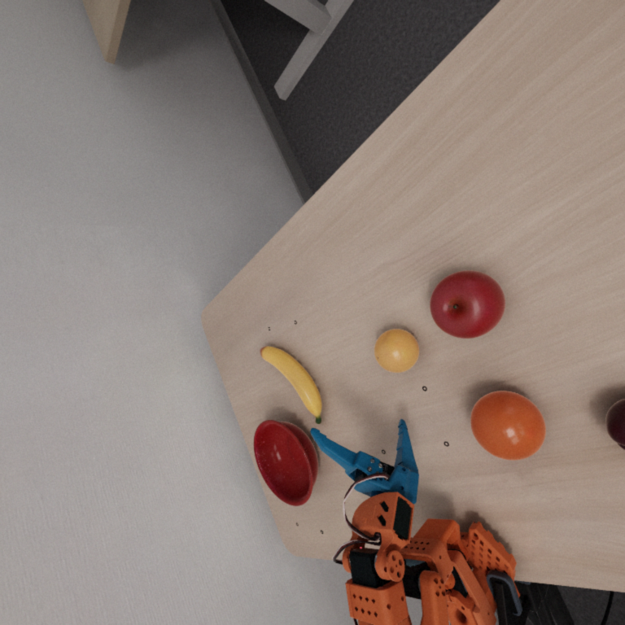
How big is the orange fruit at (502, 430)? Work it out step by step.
Physical size: about 7.0 cm
Edges: (484, 449), (531, 402)
Apparent size = sqrt((531 - 484)^2 + (449 - 402)^2) = 66 px
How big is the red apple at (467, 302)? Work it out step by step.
Physical size: about 7.3 cm
Edges: (467, 270), (467, 338)
Apparent size = 338 - 270 = 68 px
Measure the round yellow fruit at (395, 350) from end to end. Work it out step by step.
Physical size: about 5.8 cm
Edges: (374, 350), (419, 350)
Apparent size = 419 - 374 = 45 px
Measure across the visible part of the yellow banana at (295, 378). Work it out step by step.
Physical size: about 15.5 cm
Edges: (269, 346), (321, 409)
Apparent size = sqrt((321 - 269)^2 + (409 - 346)^2) = 82 px
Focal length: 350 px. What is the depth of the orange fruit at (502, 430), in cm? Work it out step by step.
Depth = focal length * physical size / apparent size = 350 * 7.0 / 66 = 37.1 cm
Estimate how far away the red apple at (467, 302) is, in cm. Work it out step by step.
Depth = focal length * physical size / apparent size = 350 * 7.3 / 68 = 37.6 cm
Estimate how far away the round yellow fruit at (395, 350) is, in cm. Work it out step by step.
Depth = focal length * physical size / apparent size = 350 * 5.8 / 45 = 45.1 cm
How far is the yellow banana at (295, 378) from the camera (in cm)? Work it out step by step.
Depth = focal length * physical size / apparent size = 350 * 15.5 / 82 = 66.2 cm
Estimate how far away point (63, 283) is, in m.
0.764
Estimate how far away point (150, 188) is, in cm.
101.7
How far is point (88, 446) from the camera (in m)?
0.671
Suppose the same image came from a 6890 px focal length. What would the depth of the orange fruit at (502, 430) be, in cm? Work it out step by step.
Depth = focal length * physical size / apparent size = 6890 * 7.0 / 66 = 730.8 cm
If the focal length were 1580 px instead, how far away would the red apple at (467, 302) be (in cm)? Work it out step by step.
Depth = focal length * physical size / apparent size = 1580 * 7.3 / 68 = 169.6 cm
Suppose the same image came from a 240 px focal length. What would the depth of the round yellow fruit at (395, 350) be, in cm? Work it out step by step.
Depth = focal length * physical size / apparent size = 240 * 5.8 / 45 = 30.9 cm
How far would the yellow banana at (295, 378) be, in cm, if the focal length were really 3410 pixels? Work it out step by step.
Depth = focal length * physical size / apparent size = 3410 * 15.5 / 82 = 644.6 cm
